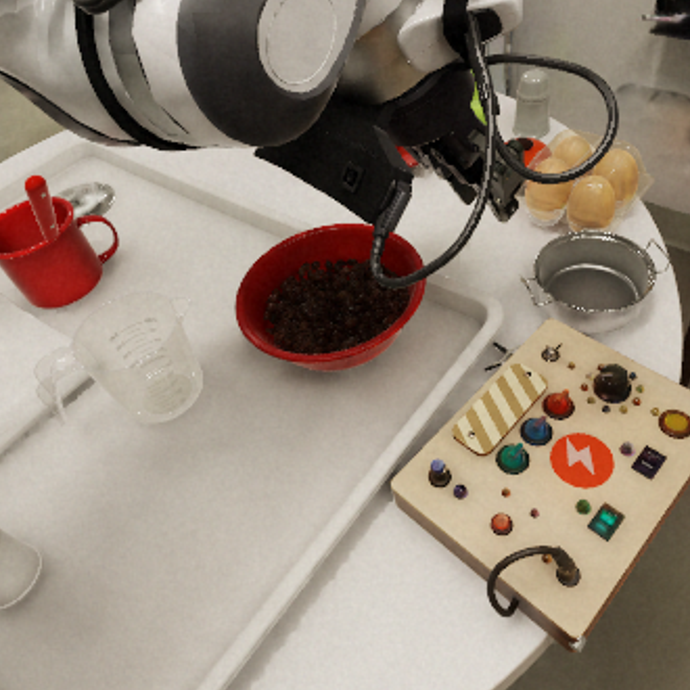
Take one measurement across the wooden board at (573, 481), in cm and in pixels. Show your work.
True size ≈ 15.0 cm
Endpoints: (461, 407), (654, 535)
Size in the image = √((654 − 461)² + (535 − 407)²) = 232 px
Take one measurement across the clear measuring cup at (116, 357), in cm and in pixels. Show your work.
True size ≈ 8.6 cm
Endpoints: (113, 299), (120, 405)
Size in the image = √((120 − 113)² + (405 − 299)²) = 106 px
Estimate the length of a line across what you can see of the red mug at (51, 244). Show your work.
True size ≈ 11.3 cm
Endpoints: (12, 205), (94, 286)
Size in the image = √((94 − 12)² + (286 − 205)²) = 115 px
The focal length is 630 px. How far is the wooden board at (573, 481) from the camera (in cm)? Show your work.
Distance from the camera = focal length × true size / size in the image = 630 × 15.0 / 232 = 40.7 cm
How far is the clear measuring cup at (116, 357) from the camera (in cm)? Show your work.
Distance from the camera = focal length × true size / size in the image = 630 × 8.6 / 106 = 51.1 cm
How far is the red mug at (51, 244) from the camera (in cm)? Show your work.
Distance from the camera = focal length × true size / size in the image = 630 × 11.3 / 115 = 61.9 cm
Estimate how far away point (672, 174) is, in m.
1.51
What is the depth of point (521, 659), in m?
0.38
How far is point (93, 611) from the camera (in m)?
0.42
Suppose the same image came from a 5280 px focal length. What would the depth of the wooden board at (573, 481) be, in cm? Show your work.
Distance from the camera = focal length × true size / size in the image = 5280 × 15.0 / 232 = 341.4 cm
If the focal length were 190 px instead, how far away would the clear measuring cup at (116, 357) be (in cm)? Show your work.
Distance from the camera = focal length × true size / size in the image = 190 × 8.6 / 106 = 15.4 cm
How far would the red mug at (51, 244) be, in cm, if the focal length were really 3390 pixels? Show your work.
Distance from the camera = focal length × true size / size in the image = 3390 × 11.3 / 115 = 333.1 cm
